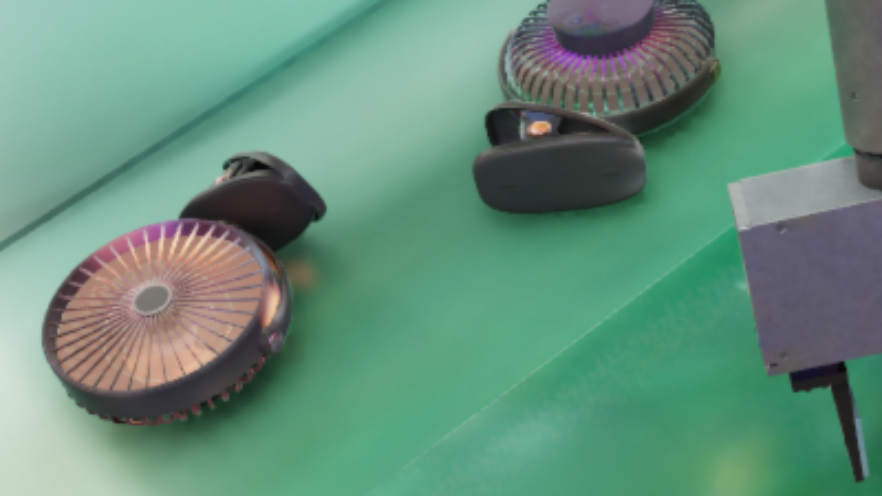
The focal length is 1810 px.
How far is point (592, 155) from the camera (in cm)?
117.4
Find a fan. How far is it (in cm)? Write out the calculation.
Location: (168, 325)
Edges: (66, 391), (325, 210)
Span in pixels = sqrt((325 - 66)**2 + (391 - 210)**2) = 316 px
Physical span ~ 20.0 cm
Depth = focal length * physical span / span in pixels = 1810 * 20.0 / 316 = 114.6 cm
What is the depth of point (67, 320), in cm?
113.2
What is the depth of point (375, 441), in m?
1.11
